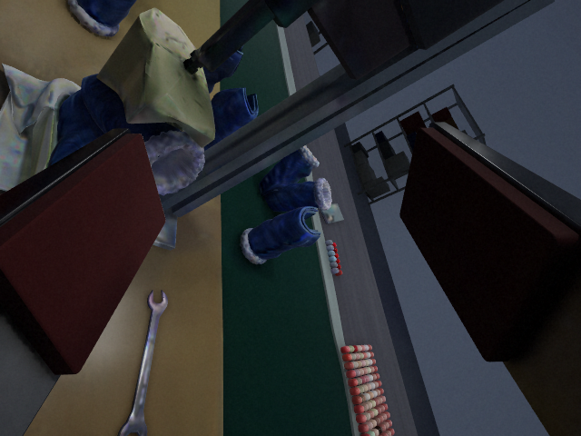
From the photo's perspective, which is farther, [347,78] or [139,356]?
[139,356]

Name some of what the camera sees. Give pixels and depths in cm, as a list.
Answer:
- blue tube (288,223): 54.4 cm
- blue trouser legs (270,183): 70.6 cm
- white crumpled sheet (33,96): 33.1 cm
- pale angular block (146,64): 24.8 cm
- steel wrench (140,429): 31.9 cm

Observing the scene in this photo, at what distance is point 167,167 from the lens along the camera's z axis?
325 millimetres

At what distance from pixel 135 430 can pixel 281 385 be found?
0.879 feet

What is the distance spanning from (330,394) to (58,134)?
640 millimetres

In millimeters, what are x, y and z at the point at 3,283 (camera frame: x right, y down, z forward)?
(-32, 7, 35)

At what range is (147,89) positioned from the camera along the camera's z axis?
0.795ft

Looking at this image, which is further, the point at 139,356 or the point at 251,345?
the point at 251,345

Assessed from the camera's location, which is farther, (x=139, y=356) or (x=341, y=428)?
(x=341, y=428)

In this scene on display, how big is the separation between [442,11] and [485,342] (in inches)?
11.42

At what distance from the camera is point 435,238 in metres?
0.061

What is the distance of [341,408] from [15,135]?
2.324 ft

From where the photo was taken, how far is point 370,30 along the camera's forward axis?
0.266 m

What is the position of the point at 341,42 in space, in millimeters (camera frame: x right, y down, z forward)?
(45, -155, 272)

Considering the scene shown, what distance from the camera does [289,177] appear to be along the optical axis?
27.49 inches

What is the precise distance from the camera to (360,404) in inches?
27.35

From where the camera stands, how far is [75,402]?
11.33 inches

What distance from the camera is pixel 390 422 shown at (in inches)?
29.81
